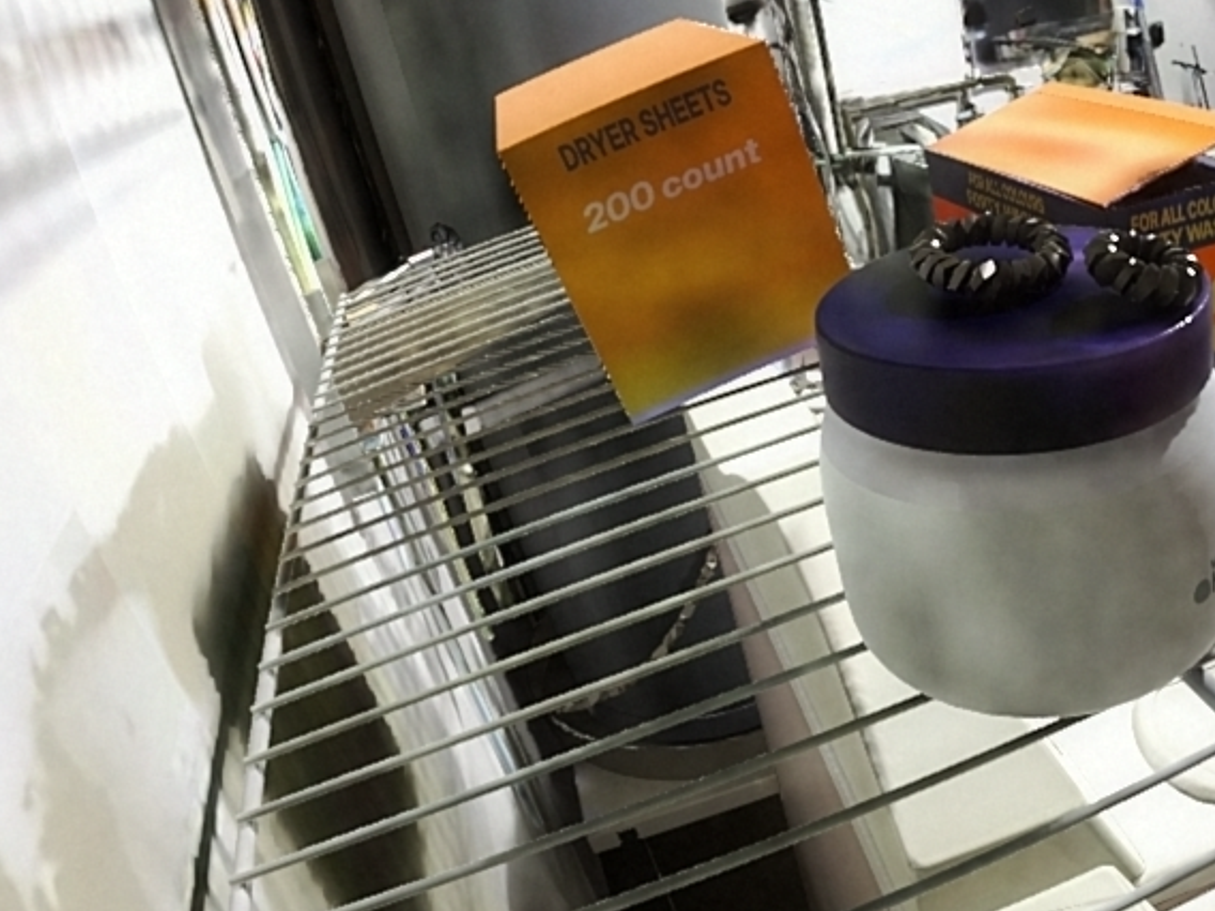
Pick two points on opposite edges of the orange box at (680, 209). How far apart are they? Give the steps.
True size ≈ 10.3 cm
Edges: (554, 265), (810, 152)
Apparent size = √((810 - 554)² + (265 - 152)²) = 280 px
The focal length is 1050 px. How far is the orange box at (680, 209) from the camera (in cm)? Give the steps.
Depth = focal length × true size / apparent size = 1050 × 10.3 / 280 = 38.6 cm
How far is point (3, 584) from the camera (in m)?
0.23
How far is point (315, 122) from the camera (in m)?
1.28
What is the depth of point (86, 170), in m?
0.37
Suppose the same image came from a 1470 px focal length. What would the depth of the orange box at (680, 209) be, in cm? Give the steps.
Depth = focal length × true size / apparent size = 1470 × 10.3 / 280 = 54.1 cm
